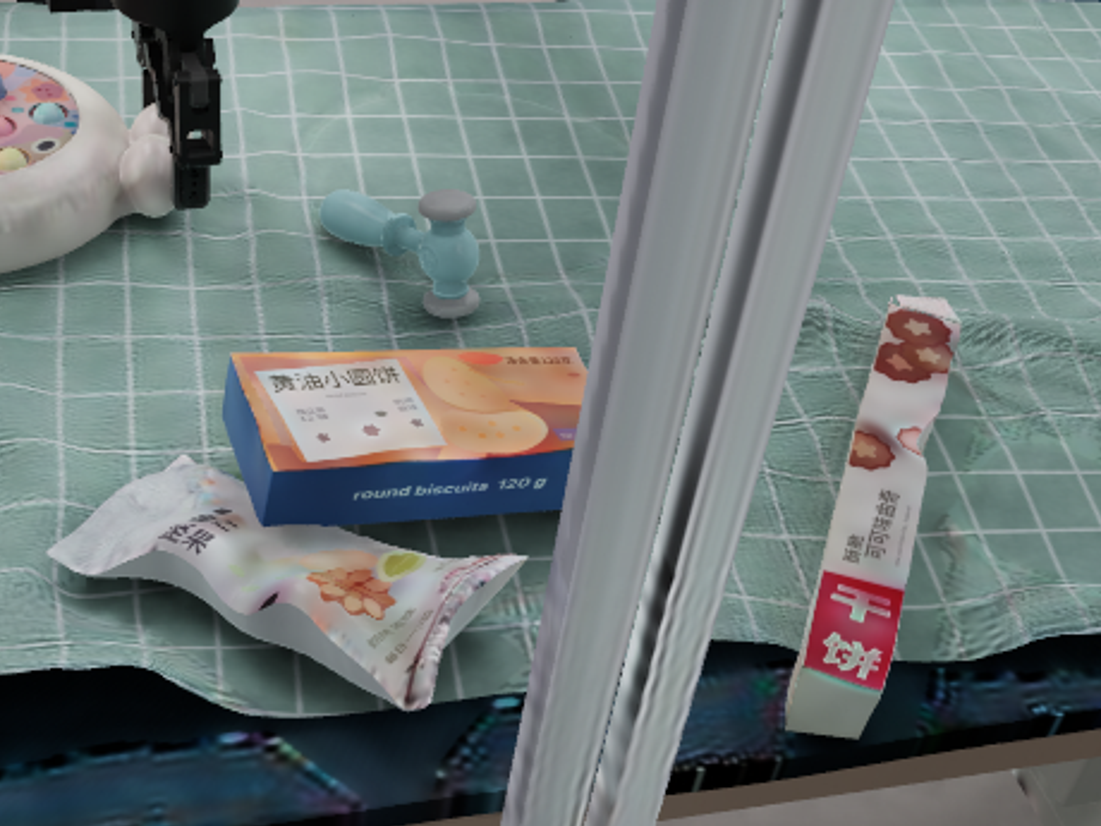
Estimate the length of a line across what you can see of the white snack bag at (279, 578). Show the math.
True size ~ 19.9 cm
Endpoints: (86, 521), (459, 631)
Apparent size = sqrt((459 - 86)**2 + (631 - 521)**2) = 389 px
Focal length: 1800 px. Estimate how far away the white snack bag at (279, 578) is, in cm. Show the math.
Distance from the camera = focal length * true size / apparent size = 1800 * 19.9 / 389 = 92.1 cm
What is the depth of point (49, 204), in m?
1.066
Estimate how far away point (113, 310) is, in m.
1.057
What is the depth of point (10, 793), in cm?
81.0
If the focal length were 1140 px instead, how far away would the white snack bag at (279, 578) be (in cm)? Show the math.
Distance from the camera = focal length * true size / apparent size = 1140 * 19.9 / 389 = 58.3 cm
